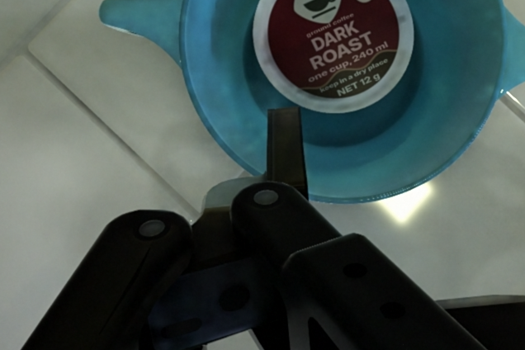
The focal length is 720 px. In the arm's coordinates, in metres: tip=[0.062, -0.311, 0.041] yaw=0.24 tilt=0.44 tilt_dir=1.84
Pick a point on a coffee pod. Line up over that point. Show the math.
Coffee pod: pixel (357, 26)
Where the gripper would land: (371, 132)
Offset right in the picture ≈ -0.006 m
Offset up in the picture ≈ 0.033 m
Picture right, in the arm's axes = (cos(yaw), sin(yaw)) = (cos(0.24), sin(0.24)) = (0.971, 0.238)
Picture up, in the arm's axes = (-sin(yaw), cos(yaw)) = (-0.238, 0.971)
Move = offset right × picture right + offset up × picture up = -0.006 × (0.971, 0.238) + 0.033 × (-0.238, 0.971) = (-0.014, 0.031) m
Goal = tip + move = (0.062, -0.311) + (-0.014, 0.031) = (0.048, -0.280) m
Length of the move = √((-0.014)² + 0.031²) = 0.034 m
Lined up already (within 0.02 m)? 0.034 ≥ 0.02, so no
